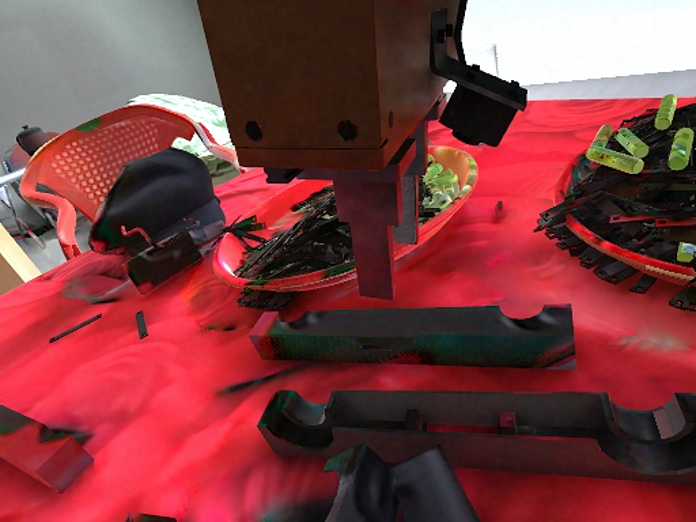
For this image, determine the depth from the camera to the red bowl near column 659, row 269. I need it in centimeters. 22.8 cm
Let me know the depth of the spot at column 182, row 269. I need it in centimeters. 48.8 cm
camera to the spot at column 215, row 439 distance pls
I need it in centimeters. 26.2 cm
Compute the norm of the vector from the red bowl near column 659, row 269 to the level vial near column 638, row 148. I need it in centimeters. 8.7 cm
